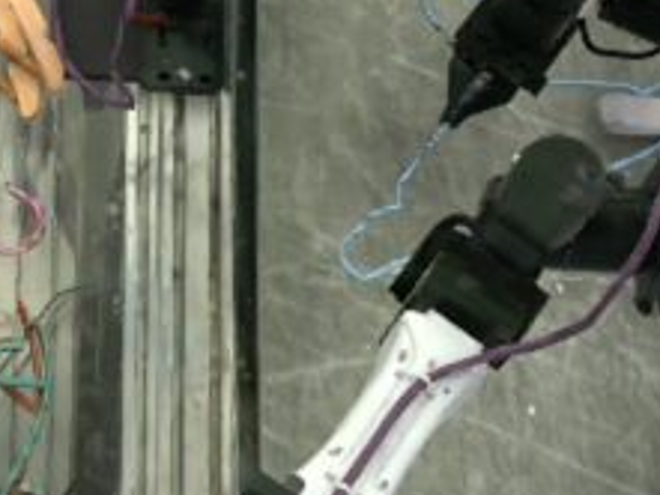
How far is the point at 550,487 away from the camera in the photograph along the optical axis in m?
1.69

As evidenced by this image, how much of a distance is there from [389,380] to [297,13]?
24.77 inches

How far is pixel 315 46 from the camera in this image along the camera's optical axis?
1.80 m

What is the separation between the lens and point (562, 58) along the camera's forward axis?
6.036 ft

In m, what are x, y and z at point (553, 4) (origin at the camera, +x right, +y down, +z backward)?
(0.168, -0.183, -1.567)

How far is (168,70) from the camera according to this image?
174.0 centimetres

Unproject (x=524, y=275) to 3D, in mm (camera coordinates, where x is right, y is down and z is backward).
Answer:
(120, 17, -1293)

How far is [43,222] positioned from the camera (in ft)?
5.46

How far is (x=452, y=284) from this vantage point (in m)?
1.31

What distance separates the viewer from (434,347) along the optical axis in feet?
4.17

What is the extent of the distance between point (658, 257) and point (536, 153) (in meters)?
0.13

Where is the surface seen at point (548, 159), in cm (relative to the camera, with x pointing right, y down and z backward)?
(13.1, -5.3, -126.0)

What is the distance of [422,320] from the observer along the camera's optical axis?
4.201 ft

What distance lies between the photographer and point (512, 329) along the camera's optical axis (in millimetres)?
1302
